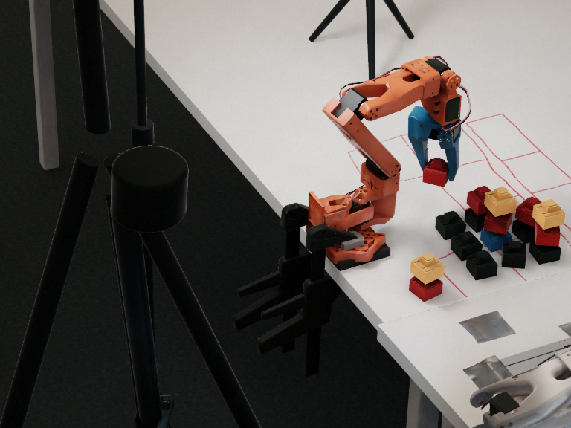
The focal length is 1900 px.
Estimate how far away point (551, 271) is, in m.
2.611
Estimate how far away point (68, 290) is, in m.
3.752
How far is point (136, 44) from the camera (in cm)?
256.1
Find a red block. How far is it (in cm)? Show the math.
Pixel: (436, 177)
Edges: (433, 184), (439, 158)
Apparent size = √((439 − 433)² + (184 − 158)²) = 27 px
Actual size ≈ 3.8 cm
Depth = focal length × actual size ÷ apparent size = 1900 × 3.8 ÷ 27 = 267.4 cm
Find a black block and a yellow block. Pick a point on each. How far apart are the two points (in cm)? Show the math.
Black block: at (450, 221), depth ≈ 265.6 cm
Yellow block: at (427, 264), depth ≈ 252.6 cm
Difference across the image ≈ 7.1 cm
Depth difference = 265.6 − 252.6 = 13.0 cm
Total distance = √(difference across the image² + depth difference²) = √(7.1² + 13.0²) = 14.8 cm
